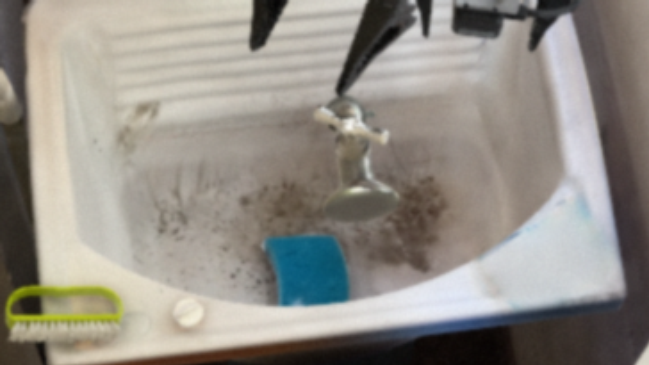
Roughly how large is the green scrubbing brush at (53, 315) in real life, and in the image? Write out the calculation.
Physical size ~ 9.8 cm
Endpoints: (5, 315), (123, 315)
Size in pixels = 123 - 5 = 118 px
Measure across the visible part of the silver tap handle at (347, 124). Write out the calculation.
Physical size ~ 5.6 cm
Endpoints: (314, 114), (388, 137)
Size in pixels = sqrt((388 - 314)**2 + (137 - 114)**2) = 77 px
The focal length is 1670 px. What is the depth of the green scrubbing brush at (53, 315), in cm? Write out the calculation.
Depth = focal length * physical size / size in pixels = 1670 * 9.8 / 118 = 138.7 cm
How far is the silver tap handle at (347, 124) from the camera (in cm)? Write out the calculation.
Depth = focal length * physical size / size in pixels = 1670 * 5.6 / 77 = 121.5 cm
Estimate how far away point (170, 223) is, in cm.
177.0
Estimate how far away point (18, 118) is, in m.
1.58
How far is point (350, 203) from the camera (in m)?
1.22
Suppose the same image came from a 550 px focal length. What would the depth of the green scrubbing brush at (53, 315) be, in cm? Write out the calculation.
Depth = focal length * physical size / size in pixels = 550 * 9.8 / 118 = 45.7 cm
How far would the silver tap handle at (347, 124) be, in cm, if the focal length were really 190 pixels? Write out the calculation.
Depth = focal length * physical size / size in pixels = 190 * 5.6 / 77 = 13.8 cm
